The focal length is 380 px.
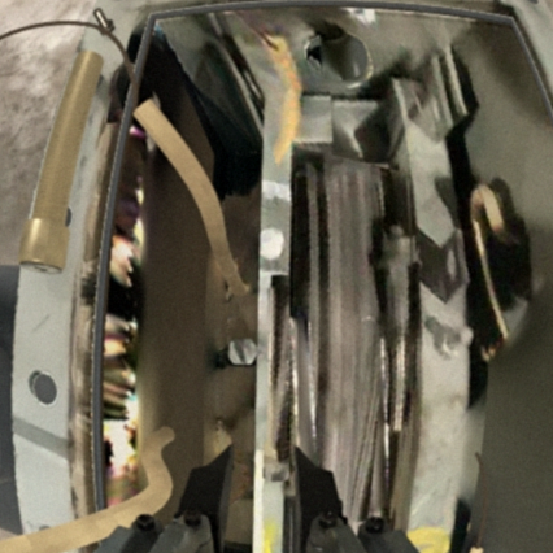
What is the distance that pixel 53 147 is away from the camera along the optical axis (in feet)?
0.48

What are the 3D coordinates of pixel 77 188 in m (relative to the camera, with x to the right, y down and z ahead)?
(-0.097, -0.041, 0.164)

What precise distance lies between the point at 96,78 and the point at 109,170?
0.182 ft

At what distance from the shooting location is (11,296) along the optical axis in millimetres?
557

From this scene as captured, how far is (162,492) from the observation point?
0.470 feet

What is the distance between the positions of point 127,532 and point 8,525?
0.75 meters

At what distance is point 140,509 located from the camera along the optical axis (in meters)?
0.13

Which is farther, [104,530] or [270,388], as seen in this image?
[270,388]

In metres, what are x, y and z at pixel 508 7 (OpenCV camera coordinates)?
(0.156, -0.171, 0.172)

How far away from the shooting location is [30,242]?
13.5cm

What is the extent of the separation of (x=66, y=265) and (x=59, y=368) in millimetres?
48

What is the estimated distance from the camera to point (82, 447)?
0.471ft

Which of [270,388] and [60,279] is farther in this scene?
[270,388]

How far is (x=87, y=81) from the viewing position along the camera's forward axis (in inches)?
6.26

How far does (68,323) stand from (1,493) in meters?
0.65

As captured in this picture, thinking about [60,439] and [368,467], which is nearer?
[60,439]

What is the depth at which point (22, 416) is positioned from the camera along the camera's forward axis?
5.77 inches
